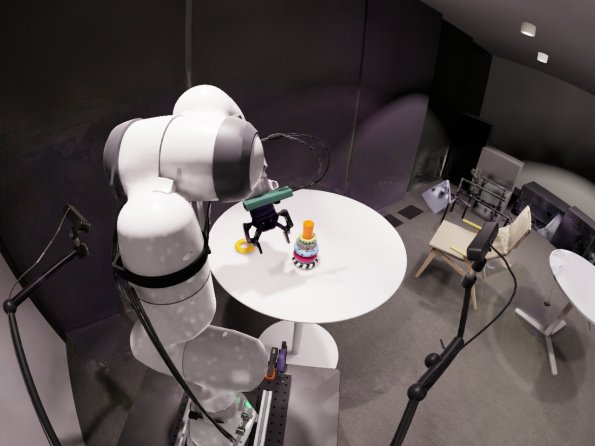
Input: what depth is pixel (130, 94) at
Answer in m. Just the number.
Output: 1.27
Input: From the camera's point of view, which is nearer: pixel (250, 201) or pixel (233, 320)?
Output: pixel (250, 201)
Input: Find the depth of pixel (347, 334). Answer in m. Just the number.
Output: 2.03
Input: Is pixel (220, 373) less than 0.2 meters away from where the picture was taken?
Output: no
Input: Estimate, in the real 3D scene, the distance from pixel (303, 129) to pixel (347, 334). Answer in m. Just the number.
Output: 1.65
